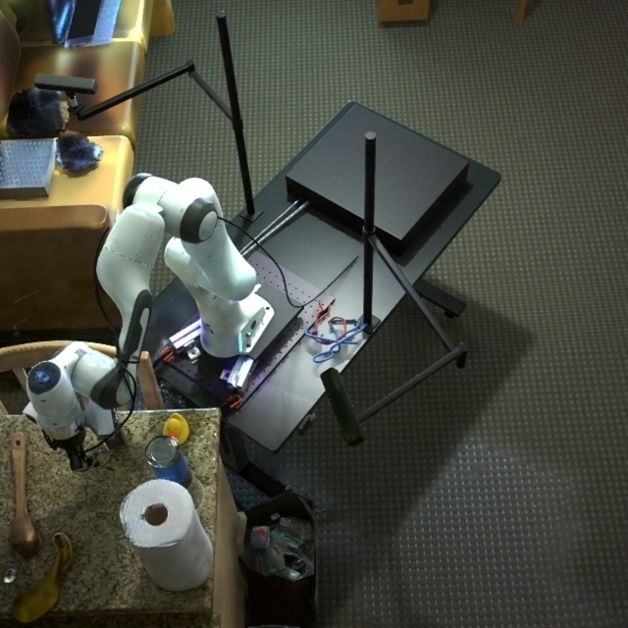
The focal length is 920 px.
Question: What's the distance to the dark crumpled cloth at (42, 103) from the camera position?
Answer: 3.58 metres.

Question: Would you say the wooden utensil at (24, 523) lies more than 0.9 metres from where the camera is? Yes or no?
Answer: Yes.

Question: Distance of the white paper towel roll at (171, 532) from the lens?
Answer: 1.82 metres.

